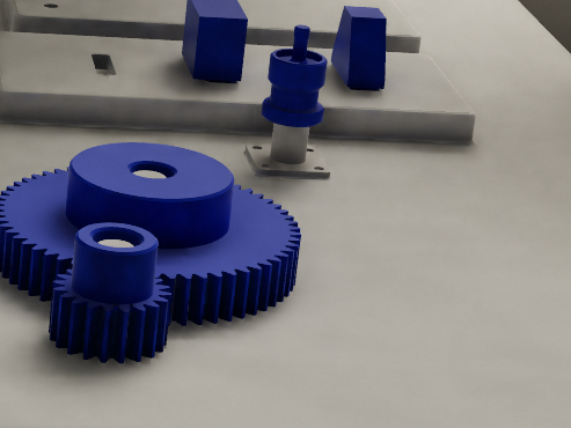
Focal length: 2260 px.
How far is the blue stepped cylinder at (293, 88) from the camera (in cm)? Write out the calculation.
True size ≈ 2.3 cm
Edges: (291, 126), (298, 24)
Size in pixels = sqrt((298 - 291)^2 + (126 - 24)^2) = 102 px
Depth = focal length * true size / size in pixels = 2260 * 2.3 / 102 = 51.0 cm
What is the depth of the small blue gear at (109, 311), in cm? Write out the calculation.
True size ≈ 2.7 cm
Edges: (105, 361), (117, 223)
Size in pixels = sqrt((117 - 105)^2 + (361 - 223)^2) = 139 px
Depth = focal length * true size / size in pixels = 2260 * 2.7 / 139 = 43.9 cm
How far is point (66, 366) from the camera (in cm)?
41.2
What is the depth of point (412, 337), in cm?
43.9
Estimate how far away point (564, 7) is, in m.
0.711
